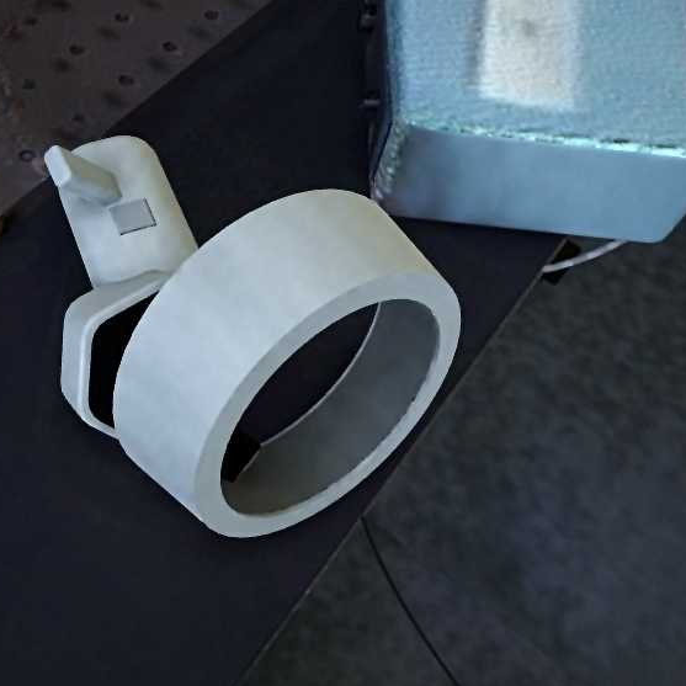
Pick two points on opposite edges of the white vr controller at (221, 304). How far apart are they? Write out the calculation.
Physical size ~ 12.5 cm
Opposite edges: (45, 154), (392, 451)
Size in the image = sqrt((392 - 45)**2 + (451 - 154)**2) = 457 px
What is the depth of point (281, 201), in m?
0.17
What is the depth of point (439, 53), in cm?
25.5
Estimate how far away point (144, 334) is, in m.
0.16
